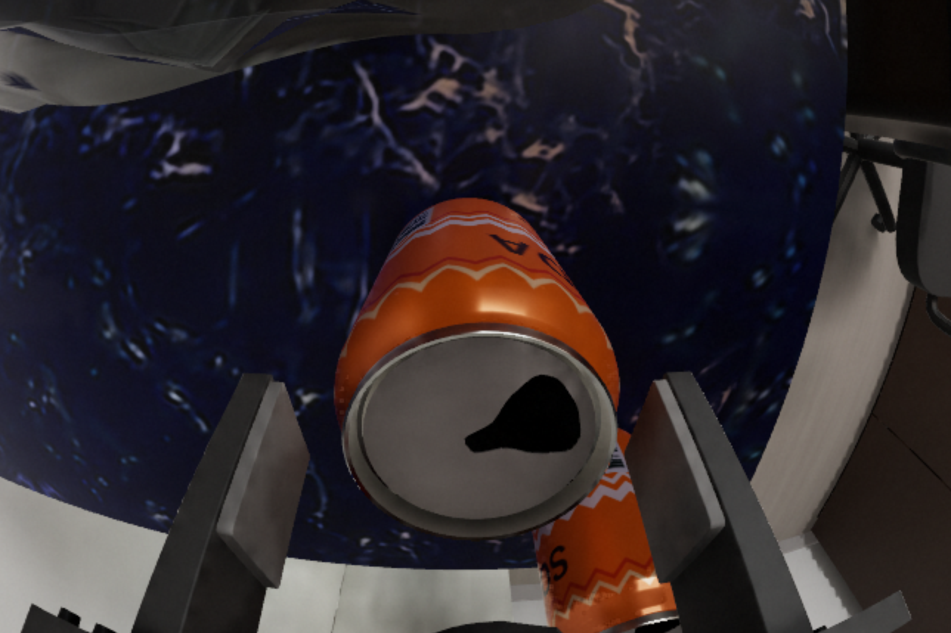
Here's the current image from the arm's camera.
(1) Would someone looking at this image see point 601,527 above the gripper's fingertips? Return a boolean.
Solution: False
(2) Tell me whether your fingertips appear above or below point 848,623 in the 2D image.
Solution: Above
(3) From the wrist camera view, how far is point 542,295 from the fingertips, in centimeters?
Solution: 3.4
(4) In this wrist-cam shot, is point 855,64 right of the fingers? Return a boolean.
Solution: True
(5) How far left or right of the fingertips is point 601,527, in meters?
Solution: right by 0.053
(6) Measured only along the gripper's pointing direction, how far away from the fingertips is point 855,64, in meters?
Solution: 0.192
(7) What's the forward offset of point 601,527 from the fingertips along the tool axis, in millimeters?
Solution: 14
